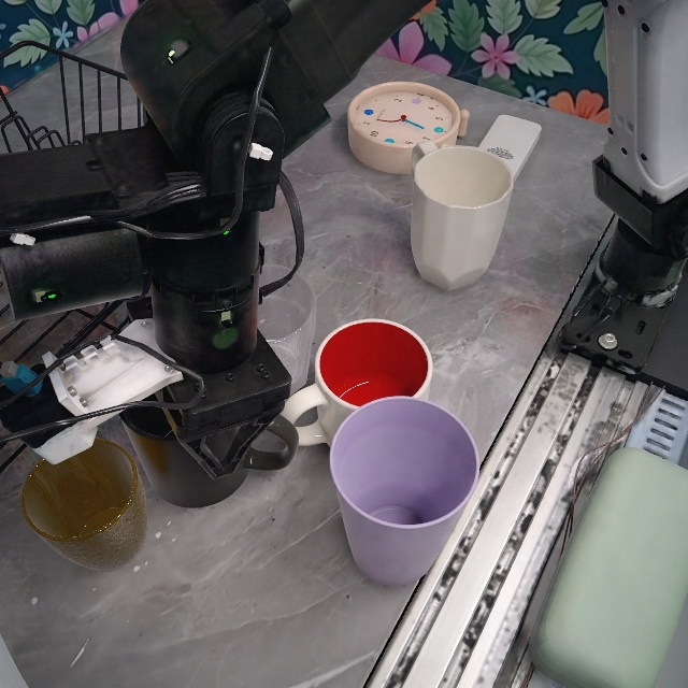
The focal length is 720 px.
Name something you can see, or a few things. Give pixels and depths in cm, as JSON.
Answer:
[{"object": "brown glass cup", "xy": [101, 514], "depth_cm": 53.3}, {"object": "cream white cup", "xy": [461, 201], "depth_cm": 67.4}, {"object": "round alarm clock", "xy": [402, 115], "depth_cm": 79.3}, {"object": "purple cup", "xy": [399, 466], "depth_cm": 49.9}, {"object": "black dish rack", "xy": [41, 45], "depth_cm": 73.3}]

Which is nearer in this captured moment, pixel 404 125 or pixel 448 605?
pixel 448 605

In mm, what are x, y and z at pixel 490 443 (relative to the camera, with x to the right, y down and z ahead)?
(117, 80, 576)

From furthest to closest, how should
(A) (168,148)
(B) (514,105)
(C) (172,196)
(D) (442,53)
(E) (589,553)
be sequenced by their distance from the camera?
1. (D) (442,53)
2. (B) (514,105)
3. (E) (589,553)
4. (A) (168,148)
5. (C) (172,196)

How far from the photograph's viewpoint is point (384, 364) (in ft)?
1.921

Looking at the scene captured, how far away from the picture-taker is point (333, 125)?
841 millimetres

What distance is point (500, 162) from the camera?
619mm

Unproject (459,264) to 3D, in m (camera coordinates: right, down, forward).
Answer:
(0.102, -0.070, 0.634)

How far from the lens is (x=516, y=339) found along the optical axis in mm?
640

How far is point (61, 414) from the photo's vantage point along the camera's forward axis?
38.1cm

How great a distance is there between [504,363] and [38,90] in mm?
669

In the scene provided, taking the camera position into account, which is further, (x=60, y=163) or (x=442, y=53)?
(x=442, y=53)

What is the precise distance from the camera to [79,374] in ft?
1.260

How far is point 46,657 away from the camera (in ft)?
1.558

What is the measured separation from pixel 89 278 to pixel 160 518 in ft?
0.876

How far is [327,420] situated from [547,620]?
0.658 feet

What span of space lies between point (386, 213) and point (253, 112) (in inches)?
18.82

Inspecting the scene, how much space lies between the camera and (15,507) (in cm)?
54.1
